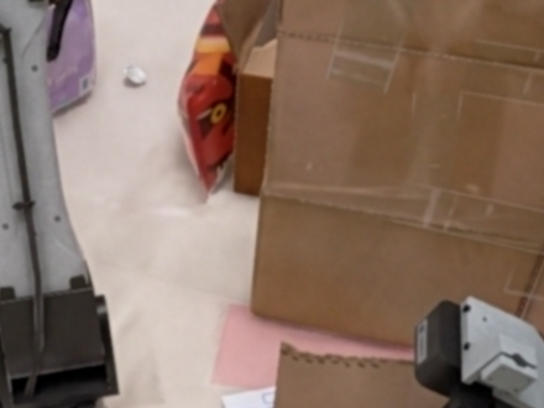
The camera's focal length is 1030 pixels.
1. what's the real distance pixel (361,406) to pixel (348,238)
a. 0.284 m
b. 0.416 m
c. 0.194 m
c
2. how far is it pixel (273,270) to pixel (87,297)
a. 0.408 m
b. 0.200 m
b
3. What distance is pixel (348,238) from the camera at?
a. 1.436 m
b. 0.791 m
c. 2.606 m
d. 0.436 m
b
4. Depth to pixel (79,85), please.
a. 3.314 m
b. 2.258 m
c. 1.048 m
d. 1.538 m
c
